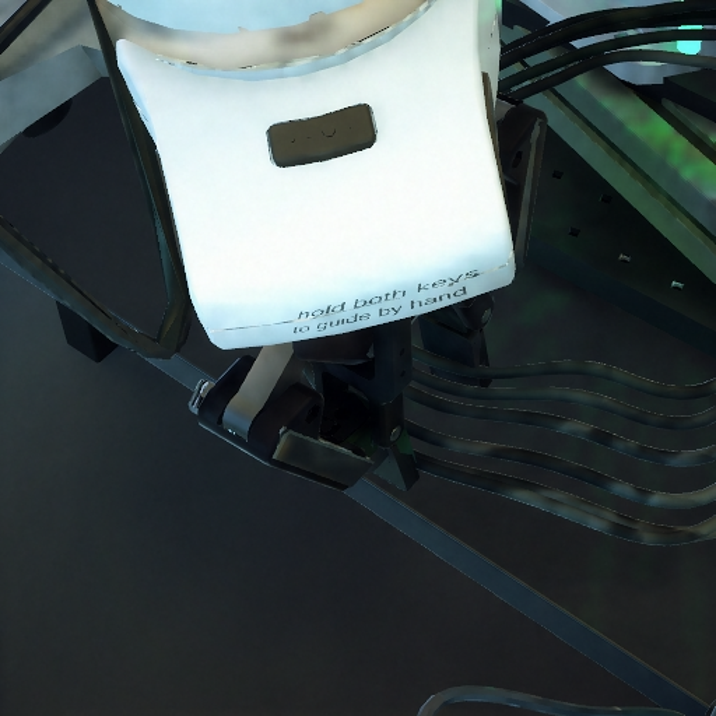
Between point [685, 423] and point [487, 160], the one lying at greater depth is point [685, 423].
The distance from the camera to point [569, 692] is 134.4 centimeters.
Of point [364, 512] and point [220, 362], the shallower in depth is point [220, 362].
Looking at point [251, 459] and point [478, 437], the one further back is point [251, 459].
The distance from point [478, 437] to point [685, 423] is 12.5 centimeters.
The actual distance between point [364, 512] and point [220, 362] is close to 91.0 centimeters.
